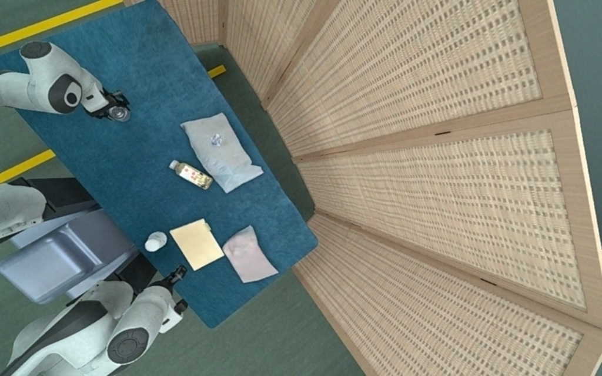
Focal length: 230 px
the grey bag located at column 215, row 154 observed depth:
104.8 cm
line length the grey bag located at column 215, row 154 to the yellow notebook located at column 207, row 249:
46.2 cm
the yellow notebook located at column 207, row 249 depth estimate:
110.7 cm
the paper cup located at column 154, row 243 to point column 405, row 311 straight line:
104.2 cm
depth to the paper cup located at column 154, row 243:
96.2 cm
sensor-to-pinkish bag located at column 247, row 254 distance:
112.7 cm
